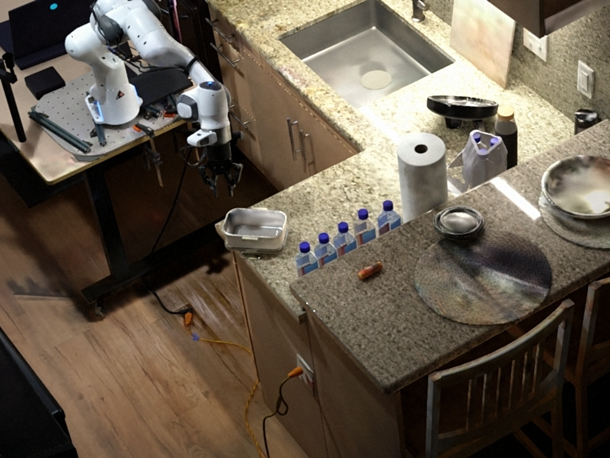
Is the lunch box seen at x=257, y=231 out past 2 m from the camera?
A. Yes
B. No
A
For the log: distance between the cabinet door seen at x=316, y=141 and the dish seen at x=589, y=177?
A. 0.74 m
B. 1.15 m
B
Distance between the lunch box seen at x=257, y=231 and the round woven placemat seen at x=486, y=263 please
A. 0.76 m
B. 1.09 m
A
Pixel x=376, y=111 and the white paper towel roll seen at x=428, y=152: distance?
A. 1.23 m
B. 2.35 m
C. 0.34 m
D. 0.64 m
D
